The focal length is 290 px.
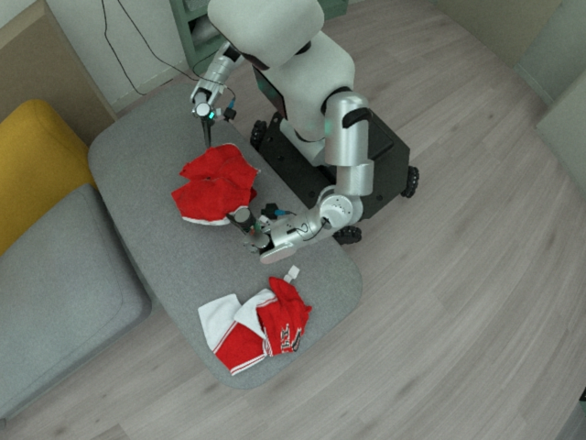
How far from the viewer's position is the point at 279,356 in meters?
0.788

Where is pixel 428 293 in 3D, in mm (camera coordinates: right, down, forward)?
(612, 332, 1203)

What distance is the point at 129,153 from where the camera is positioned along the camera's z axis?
0.939 meters

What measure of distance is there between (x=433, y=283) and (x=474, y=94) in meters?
1.363

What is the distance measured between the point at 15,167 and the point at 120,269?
550 millimetres

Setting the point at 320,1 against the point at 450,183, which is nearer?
the point at 450,183

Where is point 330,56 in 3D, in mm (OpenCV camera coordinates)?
(73, -320, 514)

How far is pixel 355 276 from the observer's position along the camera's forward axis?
880 mm

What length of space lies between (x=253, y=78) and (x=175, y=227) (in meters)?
1.094

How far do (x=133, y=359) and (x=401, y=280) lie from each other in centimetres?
123.2

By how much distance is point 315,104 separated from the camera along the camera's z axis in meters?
0.544

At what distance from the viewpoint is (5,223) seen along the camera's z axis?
76.2cm

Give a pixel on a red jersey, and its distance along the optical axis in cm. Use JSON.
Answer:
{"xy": [233, 337], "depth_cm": 76.7}

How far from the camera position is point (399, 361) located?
1.104m

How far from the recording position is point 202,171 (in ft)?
2.766

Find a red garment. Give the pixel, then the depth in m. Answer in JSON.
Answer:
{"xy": [200, 200], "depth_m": 0.785}

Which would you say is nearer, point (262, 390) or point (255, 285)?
point (255, 285)

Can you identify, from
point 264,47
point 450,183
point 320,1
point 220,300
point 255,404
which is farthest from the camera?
point 320,1

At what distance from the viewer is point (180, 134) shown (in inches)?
38.14
